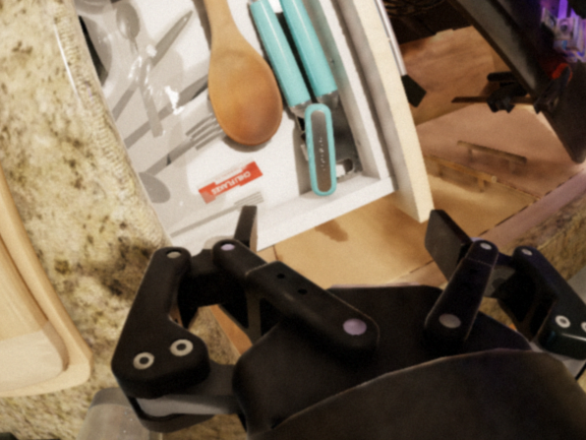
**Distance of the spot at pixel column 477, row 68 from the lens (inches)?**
42.0 inches

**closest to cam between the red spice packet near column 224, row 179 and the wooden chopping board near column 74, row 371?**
the wooden chopping board

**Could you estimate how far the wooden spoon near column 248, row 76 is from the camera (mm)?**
294 millimeters

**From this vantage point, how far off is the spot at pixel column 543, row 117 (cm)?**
66.4 centimeters

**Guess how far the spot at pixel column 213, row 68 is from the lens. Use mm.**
273 millimeters

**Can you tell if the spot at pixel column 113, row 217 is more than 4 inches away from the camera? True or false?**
true

